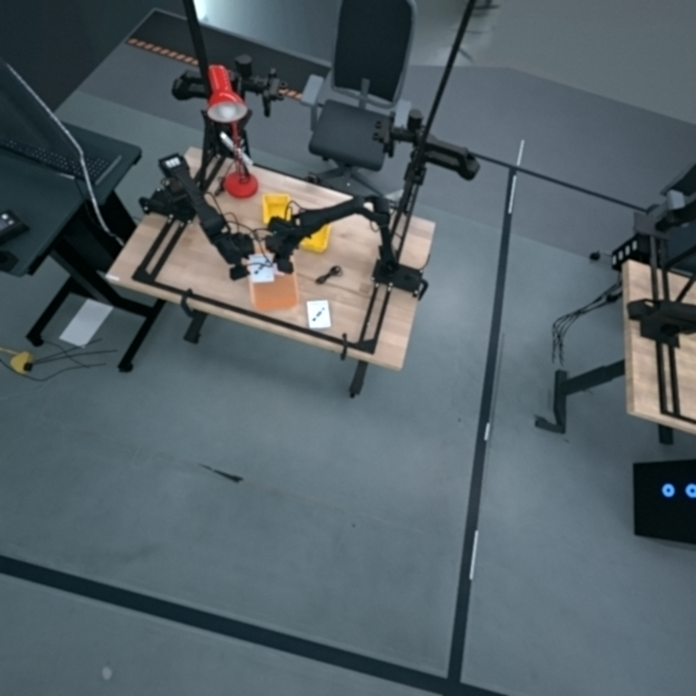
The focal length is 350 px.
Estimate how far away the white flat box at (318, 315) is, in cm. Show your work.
Real size ≈ 11.8 cm
Edges: (317, 300), (320, 328)
Size in pixels = √((320 - 317)² + (328 - 300)²) = 28 px
Depth = focal length × real size / size in pixels = 350 × 11.8 / 28 = 147.5 cm
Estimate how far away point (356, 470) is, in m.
1.990
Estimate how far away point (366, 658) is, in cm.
168.8
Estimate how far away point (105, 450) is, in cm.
187.4
